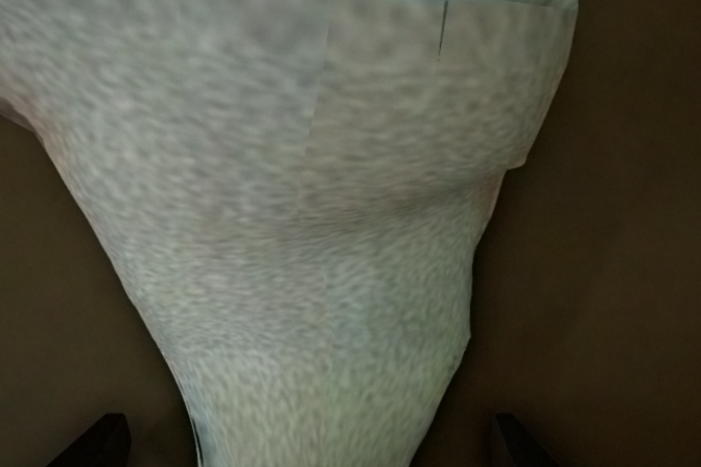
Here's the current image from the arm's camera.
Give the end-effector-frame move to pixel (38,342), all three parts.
To get to pixel (38,342): 69mm to the left, 12mm up and 17mm forward.
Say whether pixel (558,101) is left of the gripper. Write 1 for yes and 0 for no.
0
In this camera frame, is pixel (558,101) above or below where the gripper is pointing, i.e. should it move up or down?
I'd say up.
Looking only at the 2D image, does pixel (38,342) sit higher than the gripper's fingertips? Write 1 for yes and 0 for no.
1.
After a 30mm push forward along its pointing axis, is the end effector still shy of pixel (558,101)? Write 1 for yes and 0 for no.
1
